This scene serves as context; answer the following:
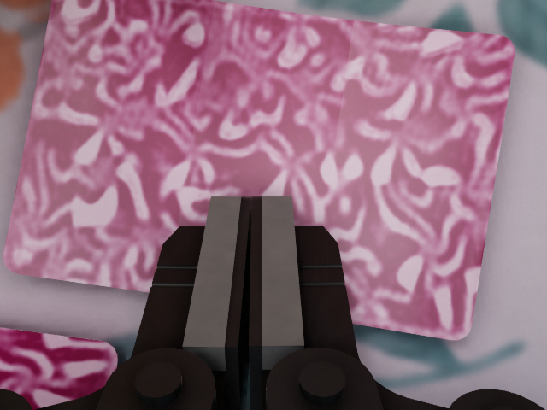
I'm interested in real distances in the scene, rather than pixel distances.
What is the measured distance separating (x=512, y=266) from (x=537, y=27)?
1.85 inches

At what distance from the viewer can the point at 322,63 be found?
0.393 ft

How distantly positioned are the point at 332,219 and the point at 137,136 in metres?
0.040

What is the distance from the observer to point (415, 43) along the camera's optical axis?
0.387 ft

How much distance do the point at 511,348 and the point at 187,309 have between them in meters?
0.068

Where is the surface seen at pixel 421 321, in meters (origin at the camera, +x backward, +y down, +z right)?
(-0.116, 0.022, 0.028)

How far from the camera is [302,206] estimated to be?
0.119 m

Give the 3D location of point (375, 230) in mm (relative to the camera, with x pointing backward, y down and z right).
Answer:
(-118, 5, 19)

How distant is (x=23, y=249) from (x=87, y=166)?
0.062 ft

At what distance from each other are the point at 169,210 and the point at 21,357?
38mm

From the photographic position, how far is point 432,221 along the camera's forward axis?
11.6 centimetres

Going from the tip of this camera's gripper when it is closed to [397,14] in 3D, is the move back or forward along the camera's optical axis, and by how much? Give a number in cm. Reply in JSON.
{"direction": "forward", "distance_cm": 1.8}

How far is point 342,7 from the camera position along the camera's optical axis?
0.404ft

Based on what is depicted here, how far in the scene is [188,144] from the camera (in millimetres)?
119

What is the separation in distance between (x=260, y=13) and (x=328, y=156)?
0.031 meters

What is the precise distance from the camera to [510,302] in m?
0.121

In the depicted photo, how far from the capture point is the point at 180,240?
0.325ft

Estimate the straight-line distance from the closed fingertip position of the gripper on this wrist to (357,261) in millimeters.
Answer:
23

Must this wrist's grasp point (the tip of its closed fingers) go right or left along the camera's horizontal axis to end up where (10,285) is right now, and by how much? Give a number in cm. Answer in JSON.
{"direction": "left", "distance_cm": 4.7}

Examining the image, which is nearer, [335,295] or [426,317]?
[335,295]

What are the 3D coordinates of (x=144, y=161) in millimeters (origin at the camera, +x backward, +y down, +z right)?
(-118, -8, -24)

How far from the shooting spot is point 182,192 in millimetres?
118

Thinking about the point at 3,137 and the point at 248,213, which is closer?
the point at 248,213

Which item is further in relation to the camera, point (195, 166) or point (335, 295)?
point (195, 166)

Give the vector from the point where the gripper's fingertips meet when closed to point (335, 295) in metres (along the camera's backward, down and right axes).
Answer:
(0.017, 0.003, 0.012)
